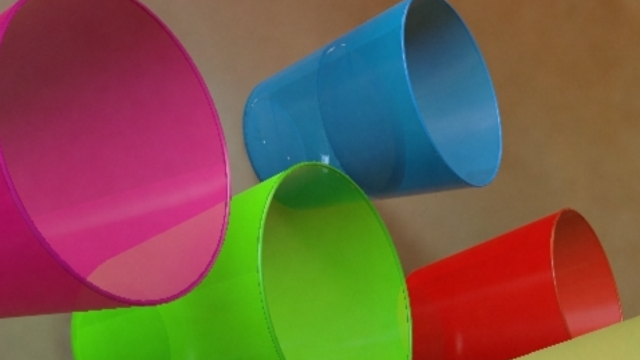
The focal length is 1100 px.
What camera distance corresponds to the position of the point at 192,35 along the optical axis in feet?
1.414

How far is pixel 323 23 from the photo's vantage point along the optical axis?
20.62 inches

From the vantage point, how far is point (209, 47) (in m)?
0.439

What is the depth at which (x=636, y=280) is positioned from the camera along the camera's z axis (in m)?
0.828

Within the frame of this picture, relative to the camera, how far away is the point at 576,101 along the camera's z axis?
0.821 metres

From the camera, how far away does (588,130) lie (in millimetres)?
826

